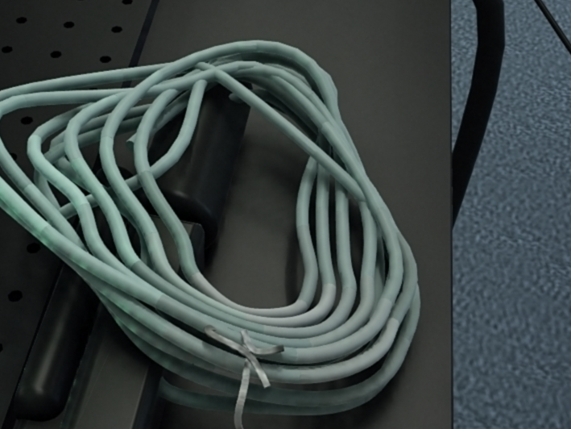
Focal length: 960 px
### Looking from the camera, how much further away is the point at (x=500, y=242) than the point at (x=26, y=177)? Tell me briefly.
Around 44.3 in deeper.

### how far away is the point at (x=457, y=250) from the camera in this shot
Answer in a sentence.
I'd say 57.5 in.

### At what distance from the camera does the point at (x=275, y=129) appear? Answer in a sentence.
The point at (x=275, y=129) sits about 18.4 in away.

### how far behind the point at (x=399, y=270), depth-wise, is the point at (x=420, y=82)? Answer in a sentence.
The point at (x=420, y=82) sits 5.4 in further back.

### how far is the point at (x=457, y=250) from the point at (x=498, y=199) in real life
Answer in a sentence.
I'd say 5.3 in.

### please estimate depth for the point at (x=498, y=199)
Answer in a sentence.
It's 60.5 in away.

